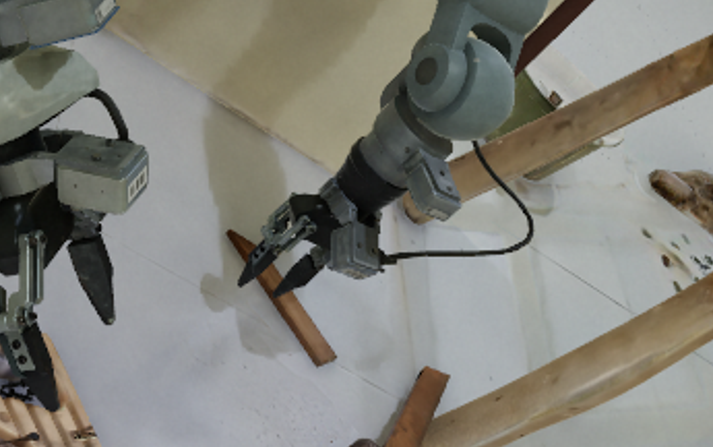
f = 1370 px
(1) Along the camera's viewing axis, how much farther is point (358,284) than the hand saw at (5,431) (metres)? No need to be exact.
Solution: The range offset of point (358,284) beyond the hand saw at (5,431) is 0.6 metres.
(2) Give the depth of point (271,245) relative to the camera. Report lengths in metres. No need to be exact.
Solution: Along the camera's viewing axis, point (271,245) is 1.3 metres out.
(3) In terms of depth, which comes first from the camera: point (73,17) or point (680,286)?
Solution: In this photo, of point (73,17) and point (680,286), the one closer to the camera is point (73,17).
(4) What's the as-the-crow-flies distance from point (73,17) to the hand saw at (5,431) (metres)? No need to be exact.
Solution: The segment joining point (73,17) and the hand saw at (5,431) has a length of 0.5 metres.
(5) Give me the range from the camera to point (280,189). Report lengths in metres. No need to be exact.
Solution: The distance from the camera to point (280,189) comes out to 1.7 metres.
